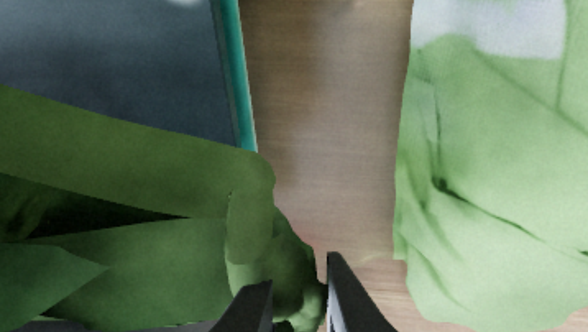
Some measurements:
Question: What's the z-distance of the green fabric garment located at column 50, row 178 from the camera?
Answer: Roughly 3.4 in.

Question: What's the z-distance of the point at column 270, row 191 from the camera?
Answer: Roughly 3.7 in.

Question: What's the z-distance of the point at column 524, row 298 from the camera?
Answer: Roughly 9.8 in.

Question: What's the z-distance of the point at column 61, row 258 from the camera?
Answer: Roughly 2.9 in.

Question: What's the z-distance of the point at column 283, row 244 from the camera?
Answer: Roughly 3.6 in.

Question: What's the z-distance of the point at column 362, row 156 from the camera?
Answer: Roughly 10.2 in.

